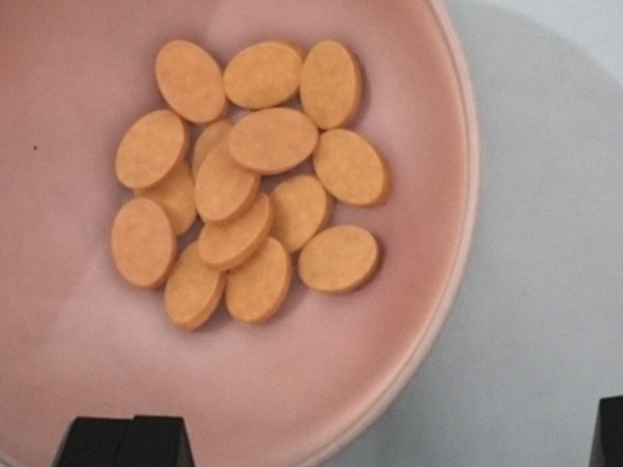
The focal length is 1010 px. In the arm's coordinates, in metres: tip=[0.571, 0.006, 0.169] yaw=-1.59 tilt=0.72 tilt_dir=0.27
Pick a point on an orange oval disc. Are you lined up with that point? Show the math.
Orange oval disc: at (250, 141)
Where the gripper would land if lowered vertically: (526, 370)
Offset right in the image ≈ -0.062 m
Offset up in the image ≈ 0.054 m
Image right, in the arm's axes = (cos(yaw), sin(yaw)) = (cos(-1.59), sin(-1.59)) = (-0.019, -1.000)
Image up, in the arm's axes = (-sin(yaw), cos(yaw)) = (1.000, -0.019)
Move = offset right · image right + offset up · image up = -0.062 · (-0.019, -1.000) + 0.054 · (1.000, -0.019) = (0.055, 0.061) m
Target = tip + move = (0.571, 0.006) + (0.055, 0.061) = (0.626, 0.067) m
Length of the move = √(0.055² + 0.061²) = 0.082 m
Lined up (within 0.02 m)? 0.082 ≥ 0.02, so no
